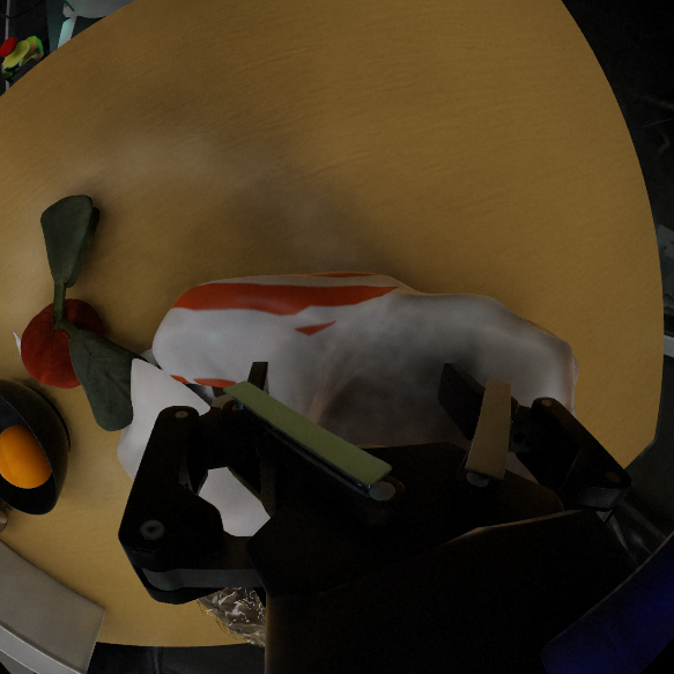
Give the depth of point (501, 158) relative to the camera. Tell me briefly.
Approximately 28.5 cm.
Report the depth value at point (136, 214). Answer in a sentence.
The camera is 24.9 cm from point (136, 214).
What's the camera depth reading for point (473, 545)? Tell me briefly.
3.7 cm or so.
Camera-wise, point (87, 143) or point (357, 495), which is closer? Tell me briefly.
Point (357, 495), I think.
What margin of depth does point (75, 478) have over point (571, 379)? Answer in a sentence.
Point (75, 478) is 13.2 cm farther back.
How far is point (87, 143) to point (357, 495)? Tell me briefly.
Best guess: 36.0 cm.
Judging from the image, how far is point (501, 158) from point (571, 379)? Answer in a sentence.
I'd say 23.8 cm.
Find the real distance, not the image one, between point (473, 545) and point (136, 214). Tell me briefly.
About 31.9 cm, straight-line.
